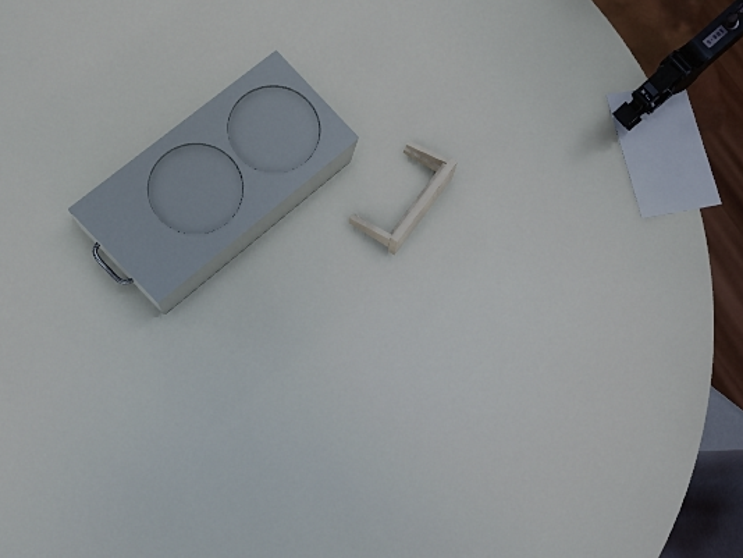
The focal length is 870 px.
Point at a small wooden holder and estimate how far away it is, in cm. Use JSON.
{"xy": [413, 216], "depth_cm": 83.5}
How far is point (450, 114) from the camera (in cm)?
91.1
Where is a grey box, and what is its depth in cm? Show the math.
Pixel: (237, 148)
Edge pixels: (171, 130), (258, 236)
Apparent size = √((258 - 171)² + (236 - 130)²) = 137 px
Physical size ≈ 13.0 cm
Depth = focal length × physical size / apparent size = 870 × 13.0 / 137 = 82.6 cm
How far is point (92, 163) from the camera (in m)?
0.870
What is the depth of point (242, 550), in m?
0.795
